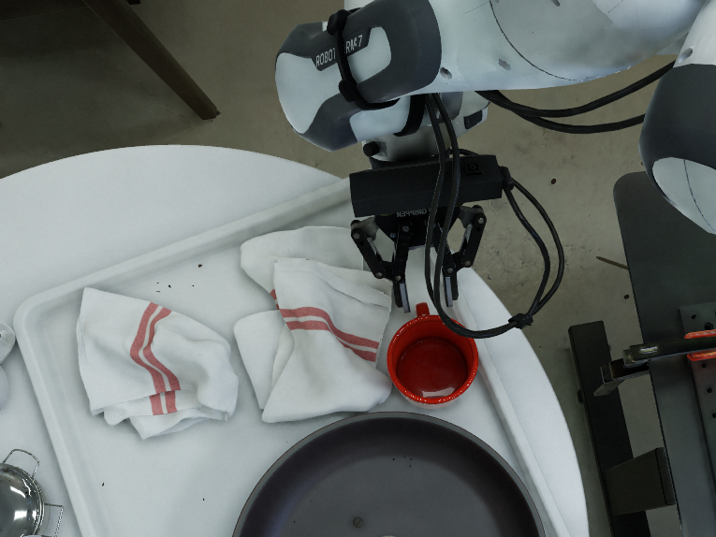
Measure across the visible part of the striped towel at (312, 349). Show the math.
Actual size ≈ 21.4 cm
Edge pixels: (312, 225), (312, 417)
Size in the image = 417 - 225 = 192 px
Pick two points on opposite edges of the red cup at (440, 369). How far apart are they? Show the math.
Actual size ≈ 9.2 cm
Edge pixels: (394, 334), (466, 389)
Size in the image = sqrt((466 - 394)^2 + (389 - 334)^2) = 91 px
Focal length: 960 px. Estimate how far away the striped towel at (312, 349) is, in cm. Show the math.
Distance = focal length * actual size / size in the image = 960 * 21.4 / 192 = 107.0 cm
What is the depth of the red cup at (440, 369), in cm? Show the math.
Distance = focal length * actual size / size in the image = 960 * 9.2 / 91 = 97.1 cm
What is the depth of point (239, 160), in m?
1.09
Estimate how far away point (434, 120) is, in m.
0.75
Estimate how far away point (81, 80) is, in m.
1.91
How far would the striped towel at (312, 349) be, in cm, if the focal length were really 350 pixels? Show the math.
Distance = focal length * actual size / size in the image = 350 * 21.4 / 192 = 39.0 cm
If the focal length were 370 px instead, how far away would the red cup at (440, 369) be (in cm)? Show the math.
Distance = focal length * actual size / size in the image = 370 * 9.2 / 91 = 37.4 cm
